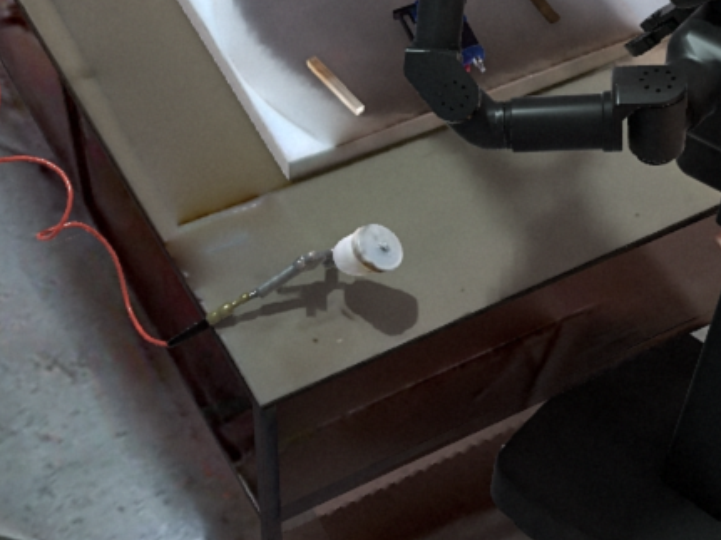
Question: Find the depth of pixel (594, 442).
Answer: 3.39 m.

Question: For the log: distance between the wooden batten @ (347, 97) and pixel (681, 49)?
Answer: 0.75 m.

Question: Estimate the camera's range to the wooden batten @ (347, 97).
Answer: 2.99 m.

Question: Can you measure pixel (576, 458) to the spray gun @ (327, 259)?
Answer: 0.88 m.

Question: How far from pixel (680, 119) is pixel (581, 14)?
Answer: 0.84 m.

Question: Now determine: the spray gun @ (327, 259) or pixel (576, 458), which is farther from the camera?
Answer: Pixel (576, 458).

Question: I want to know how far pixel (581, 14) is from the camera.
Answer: 3.17 m.

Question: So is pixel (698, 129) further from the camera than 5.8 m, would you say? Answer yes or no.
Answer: No.

